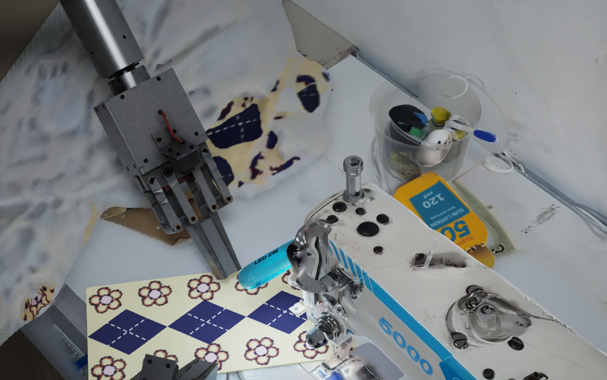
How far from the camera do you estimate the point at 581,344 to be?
0.98 metres

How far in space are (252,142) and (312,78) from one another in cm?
15.4

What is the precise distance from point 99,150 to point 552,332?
2.000 feet

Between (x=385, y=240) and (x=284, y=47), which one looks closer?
(x=385, y=240)

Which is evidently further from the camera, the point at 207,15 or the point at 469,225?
the point at 207,15

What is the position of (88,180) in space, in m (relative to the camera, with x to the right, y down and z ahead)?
(-0.233, -0.011, 1.368)

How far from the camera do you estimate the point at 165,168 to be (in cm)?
125.9

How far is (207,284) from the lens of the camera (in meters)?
1.30

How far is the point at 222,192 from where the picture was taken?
128.4cm

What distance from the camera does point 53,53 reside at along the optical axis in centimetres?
152.5

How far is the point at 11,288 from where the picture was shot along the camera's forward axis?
4.163 ft

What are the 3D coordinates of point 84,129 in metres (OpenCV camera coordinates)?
(-0.249, -0.069, 1.432)

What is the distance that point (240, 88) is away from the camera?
4.765 ft

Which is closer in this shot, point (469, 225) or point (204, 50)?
point (469, 225)

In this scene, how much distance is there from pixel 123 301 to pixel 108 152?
7.33 inches

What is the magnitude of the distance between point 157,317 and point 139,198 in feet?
0.53

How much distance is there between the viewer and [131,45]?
4.101 feet
